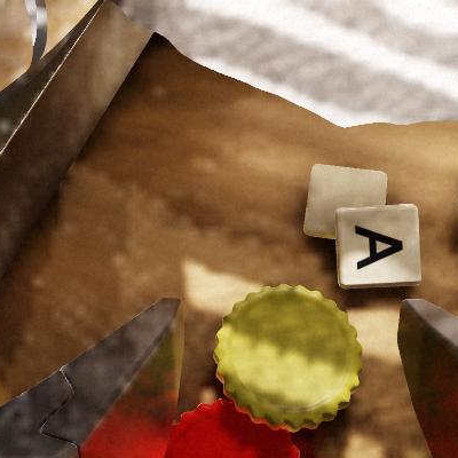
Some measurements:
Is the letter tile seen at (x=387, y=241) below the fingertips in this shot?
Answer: No.
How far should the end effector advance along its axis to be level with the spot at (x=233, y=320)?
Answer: Estimated 0.6 centimeters.
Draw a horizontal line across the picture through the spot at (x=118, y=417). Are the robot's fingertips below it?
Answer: No.
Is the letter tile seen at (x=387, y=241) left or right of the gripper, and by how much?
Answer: 2.3 centimeters to the right, roughly.
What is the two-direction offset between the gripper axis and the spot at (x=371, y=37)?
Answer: Go 2.1 centimeters to the right and 5.3 centimeters up.
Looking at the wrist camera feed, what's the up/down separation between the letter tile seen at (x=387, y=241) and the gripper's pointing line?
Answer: Nudge it 1.0 centimeters up.
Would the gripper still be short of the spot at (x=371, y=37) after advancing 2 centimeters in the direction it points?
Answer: yes
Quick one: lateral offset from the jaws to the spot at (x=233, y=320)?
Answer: I'd say 1.2 centimeters to the left.
